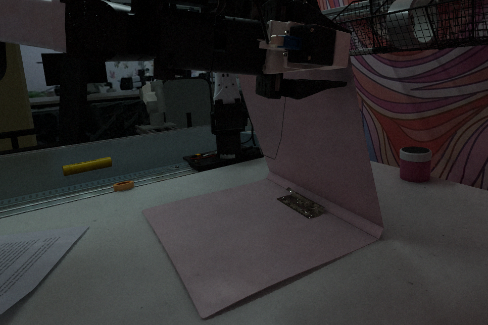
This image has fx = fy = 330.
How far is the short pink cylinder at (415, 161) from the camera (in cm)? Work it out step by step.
Actual span: about 7.4 cm
Edge pixels: (415, 146), (415, 182)
Span in pixels = 182 - 146 = 36 px
Depth = focal length * actual span / span in pixels = 330 * 7.4 / 36 = 67.8 cm
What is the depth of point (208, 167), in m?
0.797
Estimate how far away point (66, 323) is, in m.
0.323
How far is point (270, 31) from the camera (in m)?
0.319
